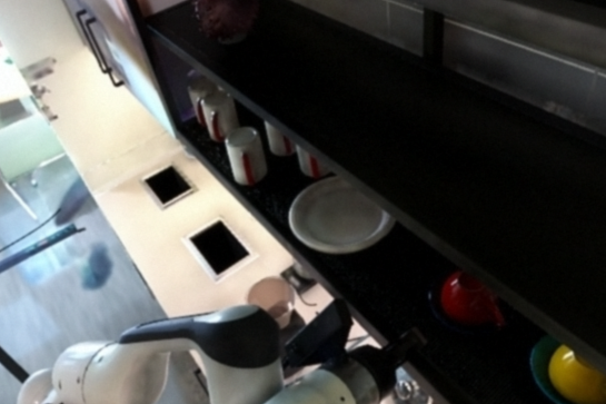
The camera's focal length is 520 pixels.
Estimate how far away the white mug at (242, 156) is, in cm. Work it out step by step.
True size ≈ 7.9 cm
Edge pixels: (230, 160), (263, 151)
Size in the image = sqrt((263 - 230)^2 + (160 - 151)^2) = 34 px
Depth = focal length * true size / size in the image = 520 * 7.9 / 34 = 120.8 cm
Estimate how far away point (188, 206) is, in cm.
222.6
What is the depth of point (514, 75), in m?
0.806
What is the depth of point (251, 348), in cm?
60.4
